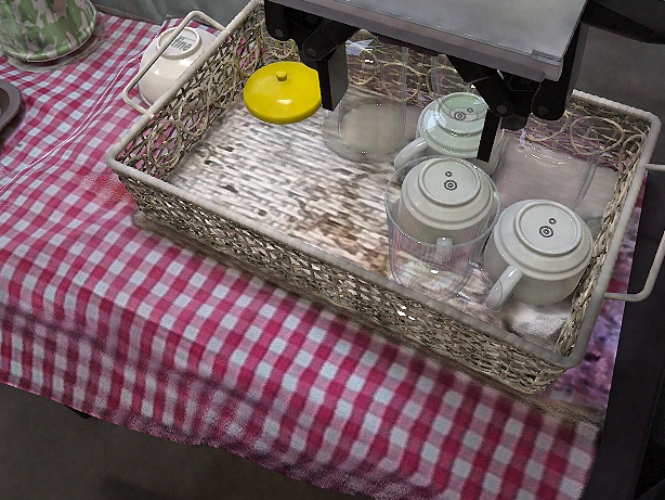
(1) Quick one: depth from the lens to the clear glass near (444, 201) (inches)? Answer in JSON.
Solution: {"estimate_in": 16.8}
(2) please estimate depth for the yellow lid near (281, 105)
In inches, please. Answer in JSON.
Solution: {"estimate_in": 23.5}
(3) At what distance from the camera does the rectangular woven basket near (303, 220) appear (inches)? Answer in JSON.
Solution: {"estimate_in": 21.3}
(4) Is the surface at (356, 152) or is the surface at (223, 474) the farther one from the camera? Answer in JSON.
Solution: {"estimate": "surface at (223, 474)"}
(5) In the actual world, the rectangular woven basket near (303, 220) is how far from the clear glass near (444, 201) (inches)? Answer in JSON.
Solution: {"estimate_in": 6.3}
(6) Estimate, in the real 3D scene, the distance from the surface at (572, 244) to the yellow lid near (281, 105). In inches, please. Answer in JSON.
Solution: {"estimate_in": 12.4}
